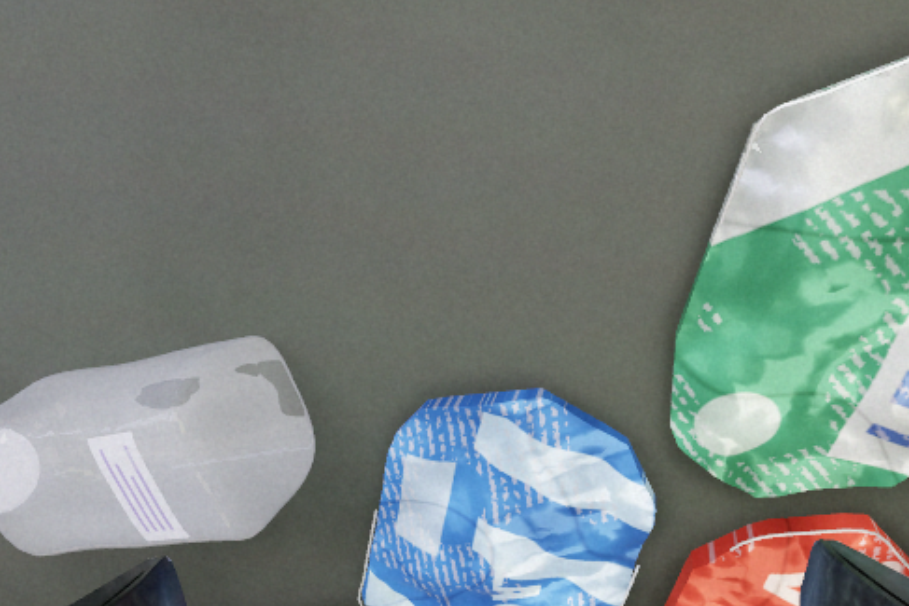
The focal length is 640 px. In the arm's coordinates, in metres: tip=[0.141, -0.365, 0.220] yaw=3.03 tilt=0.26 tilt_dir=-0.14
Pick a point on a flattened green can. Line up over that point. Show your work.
Flattened green can: pixel (835, 336)
Where the gripper would land: (579, 292)
Offset right in the picture ≈ 0.076 m
Offset up in the picture ≈ -0.004 m
Picture right, in the arm's axes = (cos(yaw), sin(yaw)) = (cos(3.03), sin(3.03)) = (-0.994, 0.111)
Picture up, in the arm's axes = (-sin(yaw), cos(yaw)) = (-0.111, -0.994)
Move = offset right * picture right + offset up * picture up = 0.076 * (-0.994, 0.111) + (-0.004) * (-0.111, -0.994) = (-0.075, 0.012) m
Goal = tip + move = (0.141, -0.365) + (-0.075, 0.012) = (0.066, -0.353) m
Length of the move = sqrt((-0.075)^2 + 0.012^2) = 0.076 m
Lined up to begin with (within 0.02 m)? 0.076 >= 0.02, so no
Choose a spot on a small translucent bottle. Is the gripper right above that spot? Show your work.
Small translucent bottle: pixel (223, 426)
Where the gripper would land: (579, 292)
Offset right in the picture ≈ -0.110 m
Offset up in the picture ≈ -0.035 m
Picture right, in the arm's axes = (cos(yaw), sin(yaw)) = (cos(3.03), sin(3.03)) = (-0.994, 0.111)
Picture up, in the arm's axes = (-sin(yaw), cos(yaw)) = (-0.111, -0.994)
Move = offset right * picture right + offset up * picture up = -0.110 * (-0.994, 0.111) + (-0.035) * (-0.111, -0.994) = (0.113, 0.023) m
Goal = tip + move = (0.141, -0.365) + (0.113, 0.023) = (0.254, -0.342) m
Length of the move = sqrt(0.113^2 + 0.023^2) = 0.115 m
Lined up (within 0.02 m)? 0.115 >= 0.02, so no
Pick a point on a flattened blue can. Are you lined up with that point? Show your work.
Flattened blue can: pixel (547, 554)
Where the gripper would land: (579, 292)
Offset right in the picture ≈ -0.006 m
Offset up in the picture ≈ -0.101 m
Picture right, in the arm's axes = (cos(yaw), sin(yaw)) = (cos(3.03), sin(3.03)) = (-0.994, 0.111)
Picture up, in the arm's axes = (-sin(yaw), cos(yaw)) = (-0.111, -0.994)
Move = offset right * picture right + offset up * picture up = -0.006 * (-0.994, 0.111) + (-0.101) * (-0.111, -0.994) = (0.017, 0.100) m
Goal = tip + move = (0.141, -0.365) + (0.017, 0.100) = (0.158, -0.265) m
Length of the move = sqrt(0.017^2 + 0.100^2) = 0.101 m
Lined up (within 0.02 m)? 0.101 >= 0.02, so no
